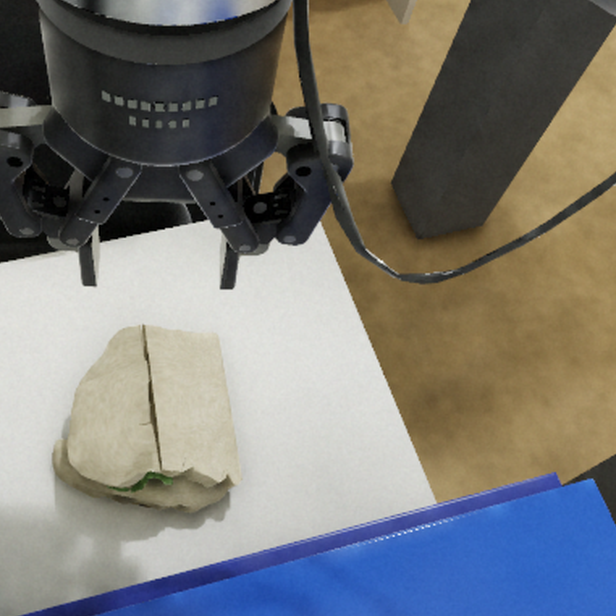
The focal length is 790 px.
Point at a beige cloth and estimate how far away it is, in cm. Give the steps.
Location: (154, 405)
Edges: (142, 505), (163, 328)
Size in the image = sqrt((163 - 142)^2 + (505 - 328)^2) = 178 px
Physical size ≈ 10.8 cm
Depth = focal length * physical size / size in the image = 790 * 10.8 / 178 = 47.9 cm
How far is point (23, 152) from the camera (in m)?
0.282
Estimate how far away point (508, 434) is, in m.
1.270
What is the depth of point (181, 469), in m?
0.451
